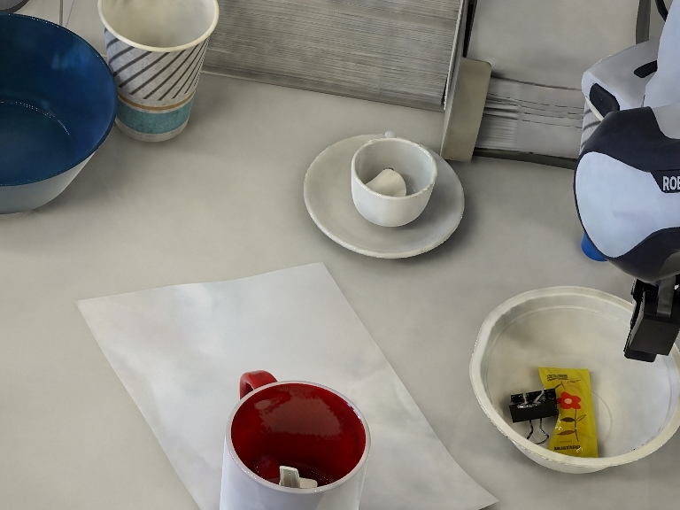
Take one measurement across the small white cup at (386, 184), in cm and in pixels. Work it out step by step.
Real span ≈ 6.7 cm
Opposite edges: (368, 220), (410, 141)
Span in the image = √((410 - 368)² + (220 - 141)²) = 89 px
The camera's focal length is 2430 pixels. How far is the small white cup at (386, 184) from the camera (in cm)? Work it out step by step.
Depth = focal length × real span / span in the image = 2430 × 6.7 / 89 = 182.9 cm
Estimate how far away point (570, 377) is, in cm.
174.0
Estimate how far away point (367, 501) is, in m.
1.668
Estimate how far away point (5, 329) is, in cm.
173.0
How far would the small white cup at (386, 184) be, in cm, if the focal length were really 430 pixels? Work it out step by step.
Depth = focal length × real span / span in the image = 430 × 6.7 / 89 = 32.4 cm
